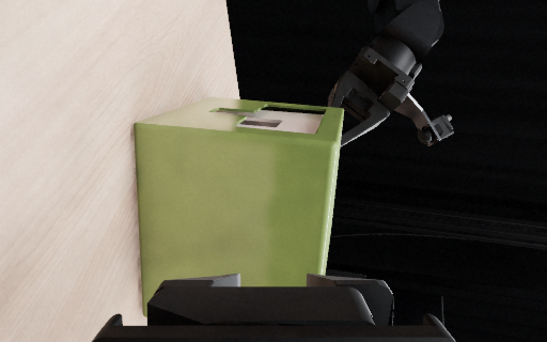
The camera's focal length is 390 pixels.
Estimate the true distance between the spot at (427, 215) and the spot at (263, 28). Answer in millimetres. 1035 mm
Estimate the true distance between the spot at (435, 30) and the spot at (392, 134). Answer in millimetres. 1331 mm
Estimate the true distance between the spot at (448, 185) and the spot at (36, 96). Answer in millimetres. 1849 mm
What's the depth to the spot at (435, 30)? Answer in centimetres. 43.3 cm
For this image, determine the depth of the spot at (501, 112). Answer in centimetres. 151.7 cm
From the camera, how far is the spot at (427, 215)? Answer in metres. 1.670 m
